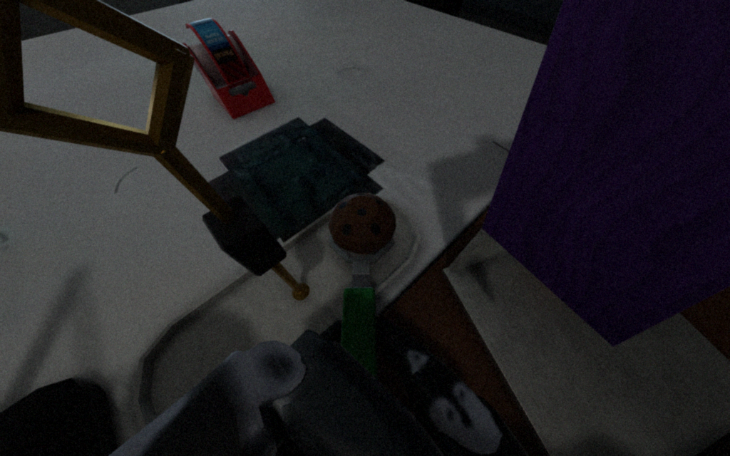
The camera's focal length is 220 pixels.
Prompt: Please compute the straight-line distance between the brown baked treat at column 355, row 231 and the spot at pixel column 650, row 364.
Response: That's roughly 19.5 centimetres.

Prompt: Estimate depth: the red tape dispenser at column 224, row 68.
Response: 25.1 centimetres from the camera.

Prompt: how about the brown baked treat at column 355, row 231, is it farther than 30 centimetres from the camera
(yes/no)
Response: No.

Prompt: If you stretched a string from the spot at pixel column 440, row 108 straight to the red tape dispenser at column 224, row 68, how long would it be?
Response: Straight line: 25.9 centimetres.

